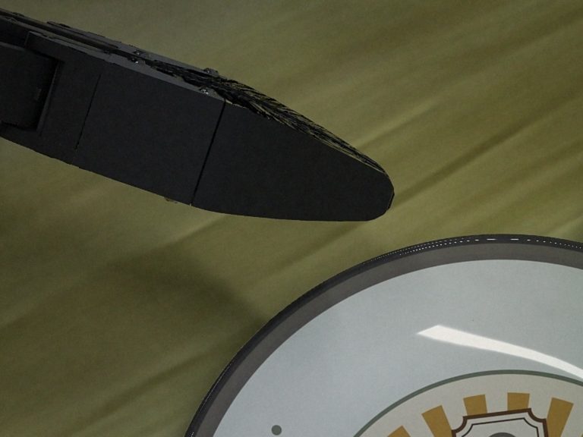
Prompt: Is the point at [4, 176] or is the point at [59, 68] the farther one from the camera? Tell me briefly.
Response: The point at [4, 176] is the farther one.

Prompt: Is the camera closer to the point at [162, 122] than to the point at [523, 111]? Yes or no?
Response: Yes

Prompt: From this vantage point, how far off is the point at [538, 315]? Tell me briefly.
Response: The camera is 527 millimetres from the point at [538, 315].

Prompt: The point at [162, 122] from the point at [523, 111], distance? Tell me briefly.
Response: About 185 millimetres.

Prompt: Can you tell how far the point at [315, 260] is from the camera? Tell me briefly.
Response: 567 millimetres, roughly.

